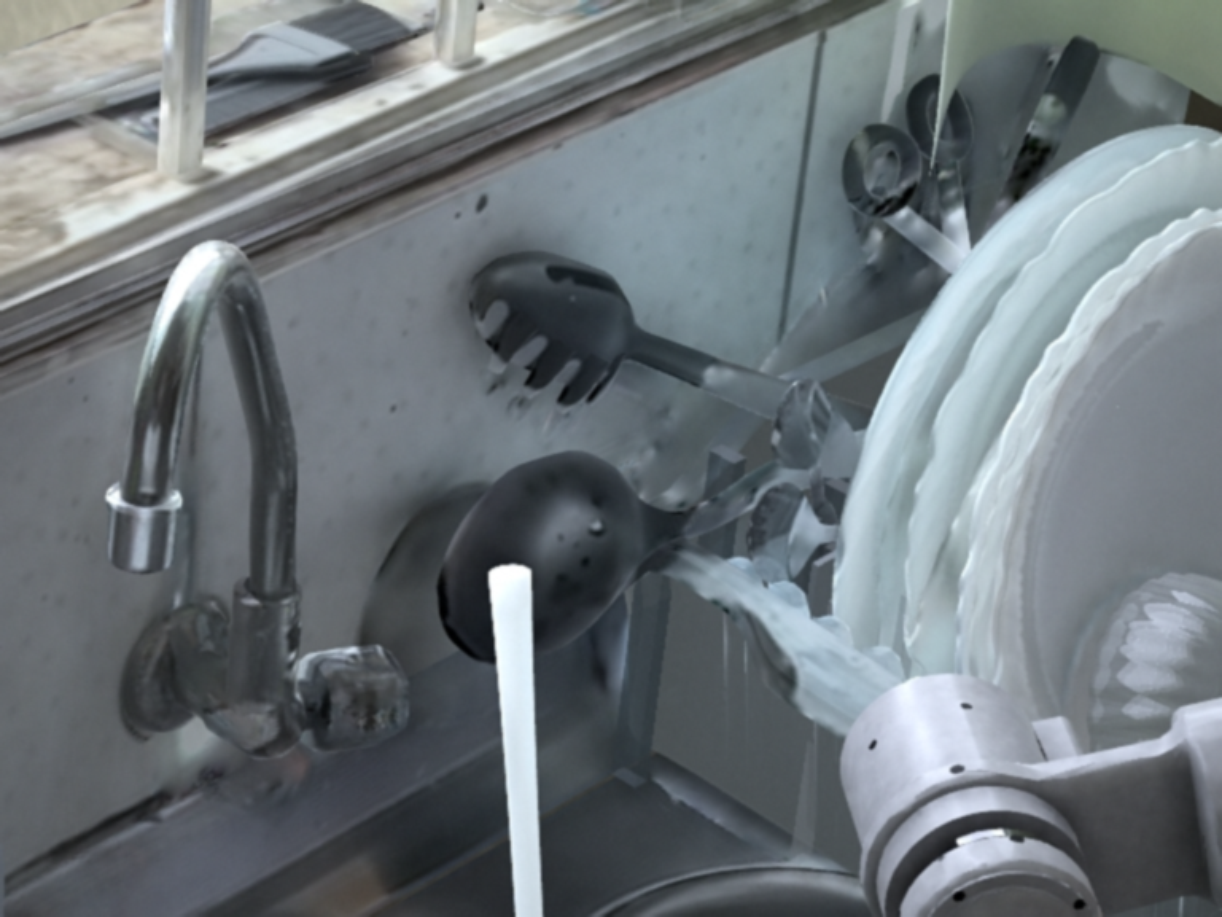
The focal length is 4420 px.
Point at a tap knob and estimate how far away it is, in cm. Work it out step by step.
Location: (349, 691)
Edge pixels: (351, 646), (355, 749)
Apparent size = √((355 − 351)² + (749 − 646)²) = 103 px
Actual size ≈ 3.6 cm
Distance from the camera = focal length × actual size ÷ apparent size = 4420 × 3.6 ÷ 103 = 154.5 cm
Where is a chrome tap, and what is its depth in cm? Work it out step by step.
Location: (260, 650)
Edge pixels: (138, 648), (298, 674)
Apparent size = √((298 − 138)² + (674 − 648)²) = 162 px
Actual size ≈ 5.8 cm
Distance from the camera = focal length × actual size ÷ apparent size = 4420 × 5.8 ÷ 162 = 158.2 cm
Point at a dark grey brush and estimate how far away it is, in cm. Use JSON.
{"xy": [311, 35], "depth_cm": 158.2}
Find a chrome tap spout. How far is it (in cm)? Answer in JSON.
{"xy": [188, 303], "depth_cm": 127.2}
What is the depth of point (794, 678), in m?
1.52
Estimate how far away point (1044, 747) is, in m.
1.31
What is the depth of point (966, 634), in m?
1.51
